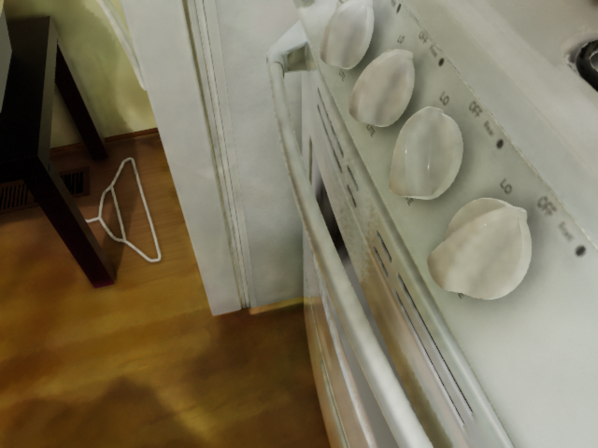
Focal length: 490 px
Input: Which of the black side table @ (x=21, y=130) and the fridge door @ (x=175, y=75) is at the front, depth-wise?
Output: fridge door
Input: Estimate the distance from the camera to point (x=396, y=394). Use inches. Just the number.
Output: 11.5
Input: Say the depth of the knob @ (x=389, y=99). Use inches. Just the number.
Output: 12.7
Input: Distance from camera to point (x=567, y=10): does it exceed 6 inches?
Output: Yes
Input: Identify the one closer to the camera: point (x=34, y=112) or point (x=274, y=39).
Output: point (x=274, y=39)
Input: quick q: point (x=13, y=77) under 80 inches from the cam?
Output: Yes
Input: Work out whether point (x=572, y=99) or point (x=423, y=61) is the more distant one.
Output: point (x=423, y=61)
